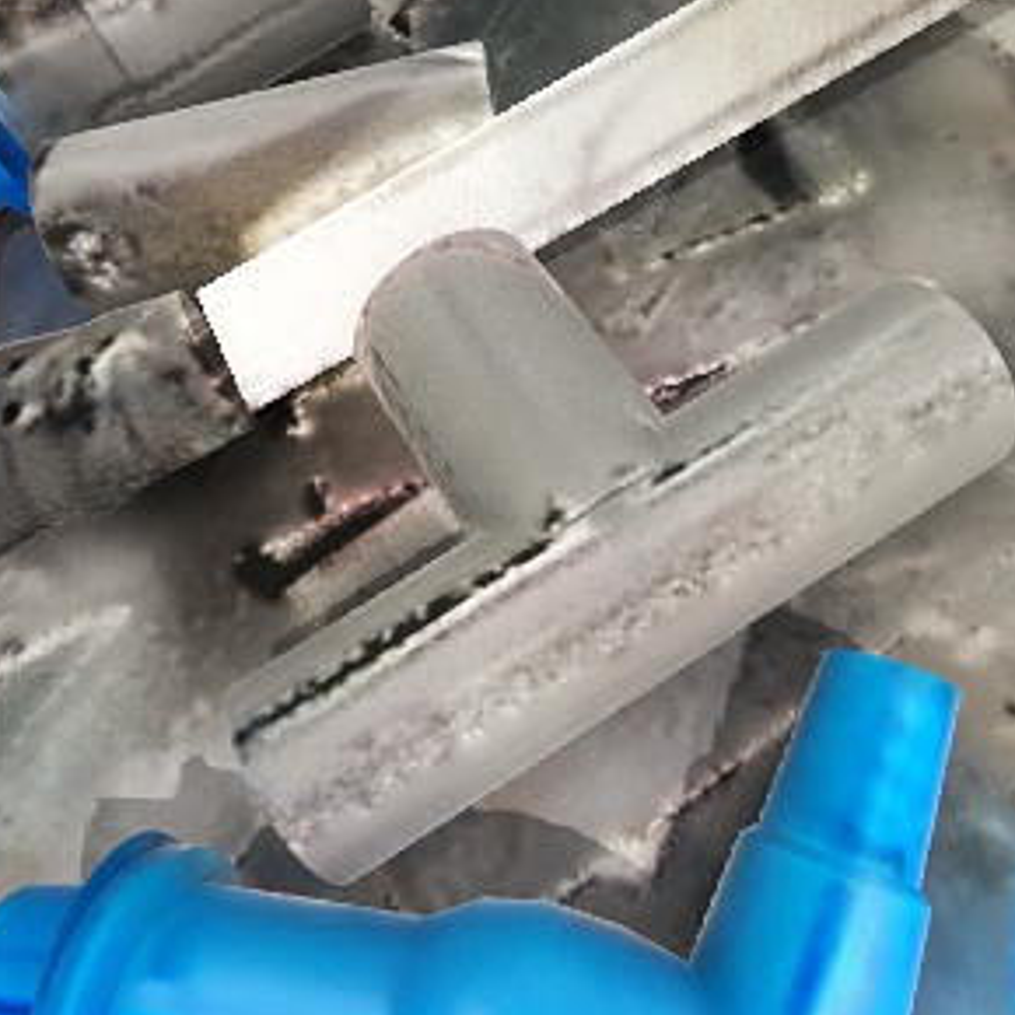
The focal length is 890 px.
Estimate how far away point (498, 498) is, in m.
0.09
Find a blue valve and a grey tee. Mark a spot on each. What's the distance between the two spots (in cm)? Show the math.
Blue valve: pixel (267, 1013), depth: about 7.4 cm
Grey tee: pixel (442, 701), depth: about 8.4 cm
Difference across the image: about 2.8 cm
Depth difference = 8.4 - 7.4 = 1.0 cm
Straight-line distance = sqrt(difference across the image^2 + depth difference^2) = sqrt(2.8^2 + 1.0^2) = 3.0 cm
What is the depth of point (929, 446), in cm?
8.9
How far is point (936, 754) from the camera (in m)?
0.08
